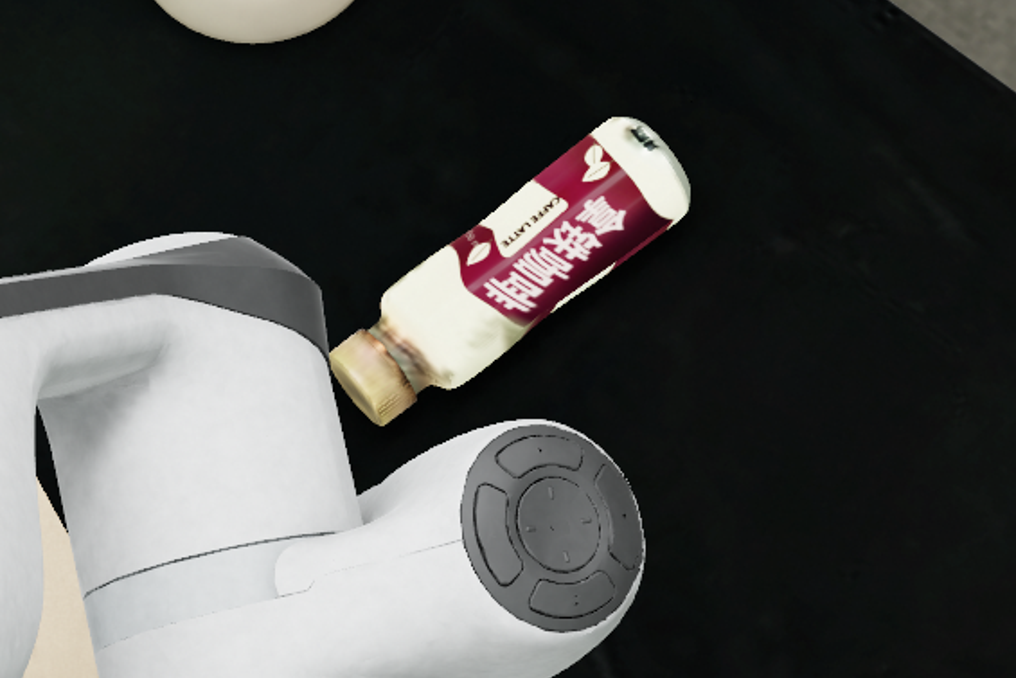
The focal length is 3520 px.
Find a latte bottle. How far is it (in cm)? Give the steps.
Pixel: (612, 189)
Endpoints: (394, 359), (670, 149)
Span in the image = √((670 − 394)² + (359 − 149)²) = 347 px
Real span ≈ 15.5 cm
Distance from the camera = focal length × real span ÷ span in the image = 3520 × 15.5 ÷ 347 = 157.2 cm
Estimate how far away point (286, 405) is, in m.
1.148
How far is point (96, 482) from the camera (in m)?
1.142
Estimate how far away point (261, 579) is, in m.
1.126
